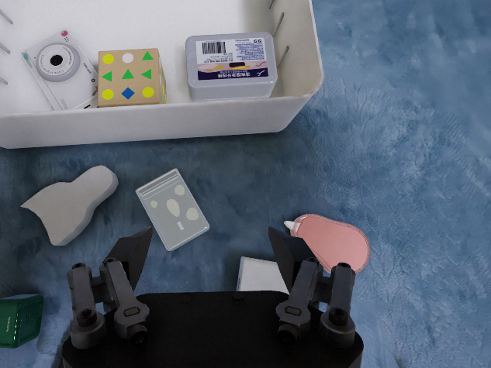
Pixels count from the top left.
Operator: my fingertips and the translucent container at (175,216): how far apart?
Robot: About 3 in.
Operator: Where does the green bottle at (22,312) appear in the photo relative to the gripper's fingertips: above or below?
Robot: Below.
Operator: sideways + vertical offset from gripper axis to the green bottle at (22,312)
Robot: 6 in left, then 3 in down.
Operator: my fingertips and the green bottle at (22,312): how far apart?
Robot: About 7 in.
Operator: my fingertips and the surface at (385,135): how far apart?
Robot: About 9 in.
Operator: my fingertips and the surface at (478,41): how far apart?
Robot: About 16 in.
